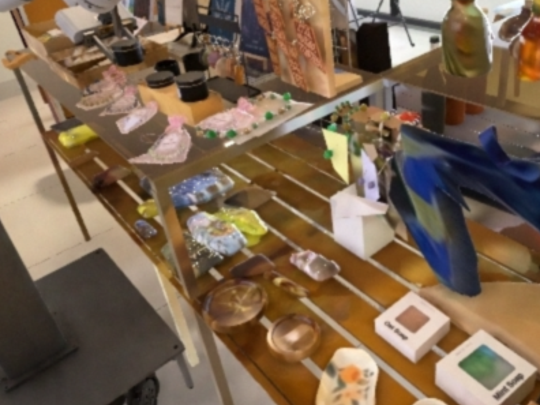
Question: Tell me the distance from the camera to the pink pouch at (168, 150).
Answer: 94.9cm.

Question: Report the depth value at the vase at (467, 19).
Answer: 100.7cm.

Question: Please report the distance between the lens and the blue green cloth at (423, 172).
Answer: 82.8cm.

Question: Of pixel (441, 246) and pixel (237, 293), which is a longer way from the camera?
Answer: Pixel (237, 293).

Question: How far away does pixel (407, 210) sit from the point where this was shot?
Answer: 94.6cm.

